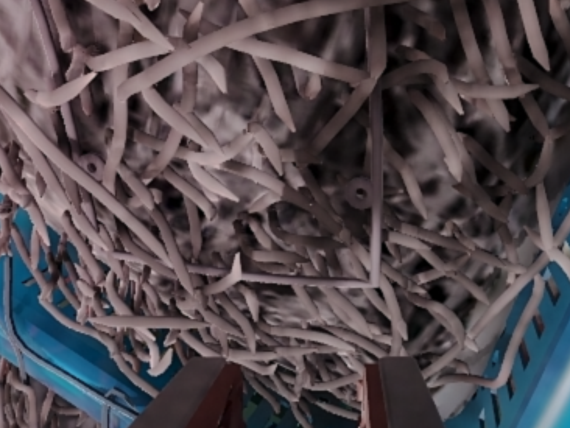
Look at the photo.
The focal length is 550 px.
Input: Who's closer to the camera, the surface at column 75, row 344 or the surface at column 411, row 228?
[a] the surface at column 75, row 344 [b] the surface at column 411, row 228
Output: b
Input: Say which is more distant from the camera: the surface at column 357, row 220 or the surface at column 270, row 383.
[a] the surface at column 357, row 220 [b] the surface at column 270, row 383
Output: b
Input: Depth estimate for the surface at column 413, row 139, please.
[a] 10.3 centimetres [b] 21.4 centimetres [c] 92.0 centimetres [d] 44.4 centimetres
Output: a
